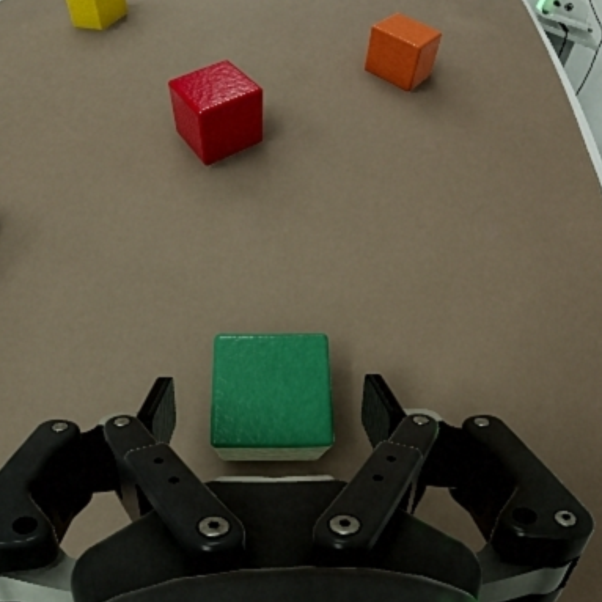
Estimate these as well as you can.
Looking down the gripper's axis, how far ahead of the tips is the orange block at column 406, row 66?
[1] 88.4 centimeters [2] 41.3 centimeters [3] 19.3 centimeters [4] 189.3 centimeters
3
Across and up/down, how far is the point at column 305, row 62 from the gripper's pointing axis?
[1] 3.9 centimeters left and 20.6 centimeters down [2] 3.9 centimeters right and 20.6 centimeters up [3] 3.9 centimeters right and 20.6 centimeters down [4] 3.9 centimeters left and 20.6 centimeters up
2
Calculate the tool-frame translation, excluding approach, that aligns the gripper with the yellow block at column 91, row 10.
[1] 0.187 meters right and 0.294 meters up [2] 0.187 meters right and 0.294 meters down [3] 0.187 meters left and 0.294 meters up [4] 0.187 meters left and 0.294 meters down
3
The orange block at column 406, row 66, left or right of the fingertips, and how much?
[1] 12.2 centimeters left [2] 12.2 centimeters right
2
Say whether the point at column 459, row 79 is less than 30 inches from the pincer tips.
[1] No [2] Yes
2
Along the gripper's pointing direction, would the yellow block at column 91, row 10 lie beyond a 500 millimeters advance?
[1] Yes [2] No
2
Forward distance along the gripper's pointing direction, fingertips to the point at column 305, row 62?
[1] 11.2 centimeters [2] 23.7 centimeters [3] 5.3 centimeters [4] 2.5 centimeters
2
